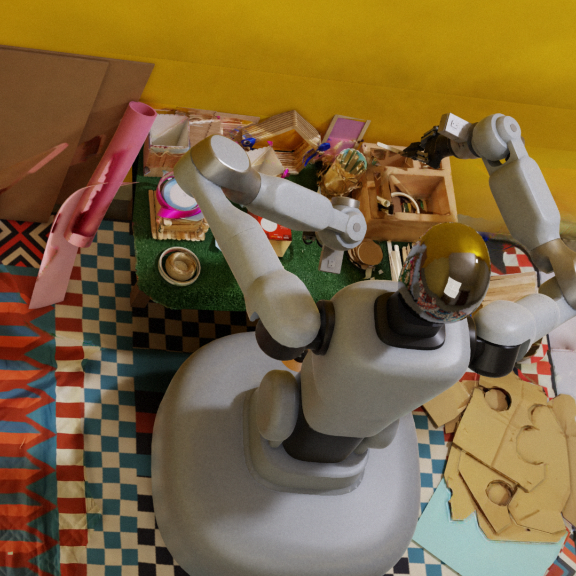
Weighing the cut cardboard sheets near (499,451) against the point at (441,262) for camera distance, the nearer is the point at (441,262).
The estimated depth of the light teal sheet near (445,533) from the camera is 14 ft.
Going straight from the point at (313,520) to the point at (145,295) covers 2 ft.
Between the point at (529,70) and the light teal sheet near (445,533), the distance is 3 ft.
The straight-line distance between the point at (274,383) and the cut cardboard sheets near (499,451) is 3 ft.
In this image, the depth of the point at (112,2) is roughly 12 ft.
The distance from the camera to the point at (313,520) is 13 ft.
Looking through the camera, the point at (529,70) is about 13 ft away.
